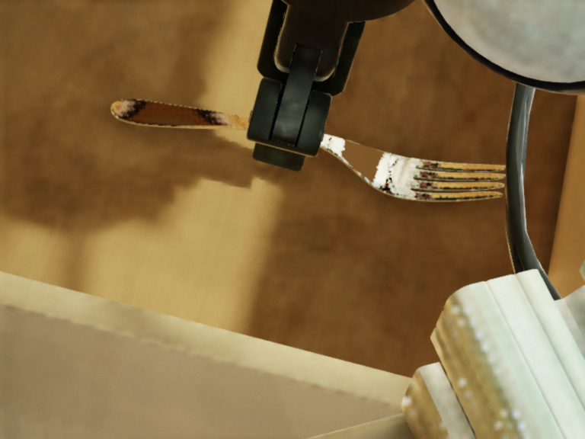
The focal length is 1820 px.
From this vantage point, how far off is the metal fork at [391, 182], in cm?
The camera is 76.0 centimeters from the metal fork at [391, 182].
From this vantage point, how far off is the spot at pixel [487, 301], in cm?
The camera is 27.0 centimeters from the spot at pixel [487, 301].
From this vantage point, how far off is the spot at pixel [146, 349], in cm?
The camera is 56.4 centimeters from the spot at pixel [146, 349].
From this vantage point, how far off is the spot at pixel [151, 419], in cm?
The camera is 59.8 centimeters from the spot at pixel [151, 419].
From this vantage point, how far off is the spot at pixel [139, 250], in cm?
The camera is 75.8 centimeters from the spot at pixel [139, 250].
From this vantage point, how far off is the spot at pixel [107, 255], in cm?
The camera is 75.5 centimeters from the spot at pixel [107, 255].
